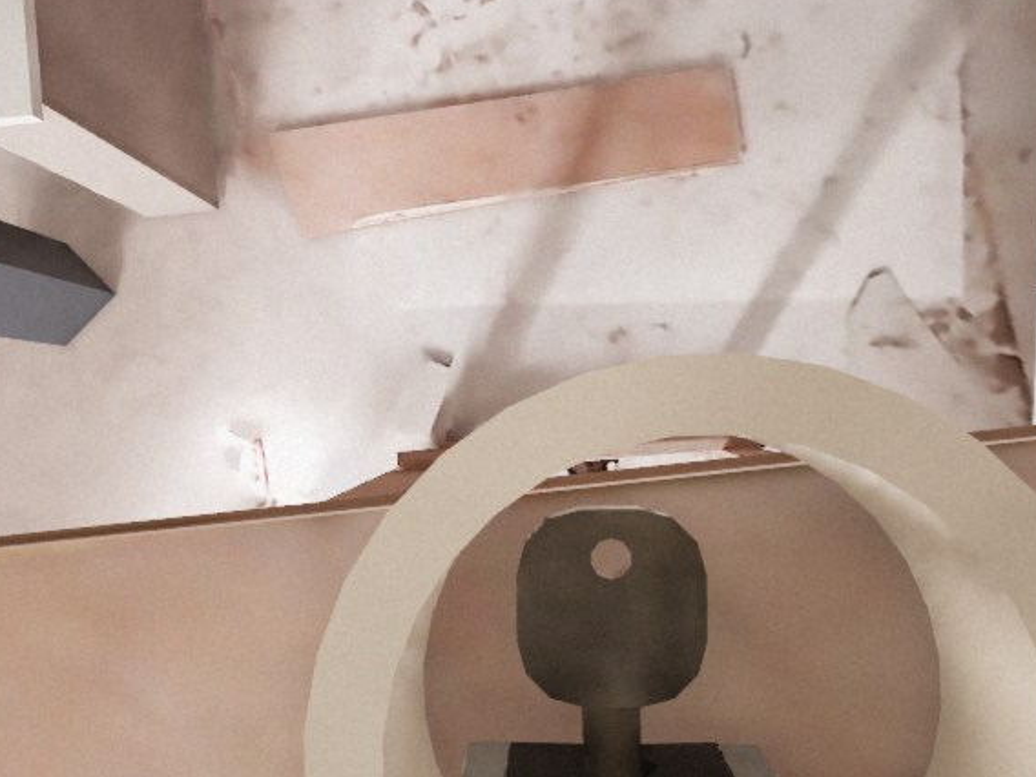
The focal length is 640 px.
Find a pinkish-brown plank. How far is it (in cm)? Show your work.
Position in the image: (600, 141)
Opposite edges: (284, 186), (736, 117)
Apparent size = √((736 - 284)² + (186 - 117)²) = 457 px
Real size ≈ 84.1 cm
Depth = focal length · real size / apparent size = 640 · 84.1 / 457 = 117.8 cm
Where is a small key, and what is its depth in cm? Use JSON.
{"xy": [600, 646], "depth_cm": 7.8}
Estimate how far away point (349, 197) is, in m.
1.190
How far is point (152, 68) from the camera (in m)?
1.040
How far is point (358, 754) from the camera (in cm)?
7.2
